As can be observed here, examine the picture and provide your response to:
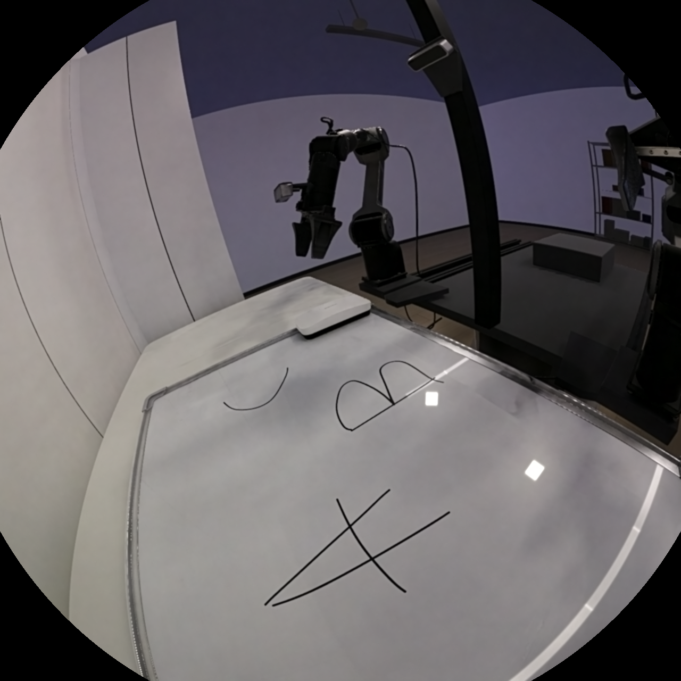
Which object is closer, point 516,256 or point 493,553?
point 493,553

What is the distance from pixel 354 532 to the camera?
0.155m

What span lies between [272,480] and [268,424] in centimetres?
7.5

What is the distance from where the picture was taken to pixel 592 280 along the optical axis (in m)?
0.464

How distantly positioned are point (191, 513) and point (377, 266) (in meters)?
0.584

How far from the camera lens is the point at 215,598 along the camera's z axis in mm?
113

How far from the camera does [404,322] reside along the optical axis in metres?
0.405

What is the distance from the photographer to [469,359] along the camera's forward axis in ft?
0.953

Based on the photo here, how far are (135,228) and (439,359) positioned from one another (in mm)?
869

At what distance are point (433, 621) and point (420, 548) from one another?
0.053m

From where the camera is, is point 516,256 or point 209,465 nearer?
point 209,465

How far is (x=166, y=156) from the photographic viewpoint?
557 mm

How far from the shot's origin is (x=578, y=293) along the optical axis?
43.1cm

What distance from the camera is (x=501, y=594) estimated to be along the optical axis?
0.086 meters

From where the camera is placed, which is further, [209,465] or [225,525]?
[209,465]

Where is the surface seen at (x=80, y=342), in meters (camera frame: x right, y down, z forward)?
(-0.510, 0.005, 0.353)

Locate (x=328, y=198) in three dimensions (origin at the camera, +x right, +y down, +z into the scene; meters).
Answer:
(-0.022, -0.262, 0.450)
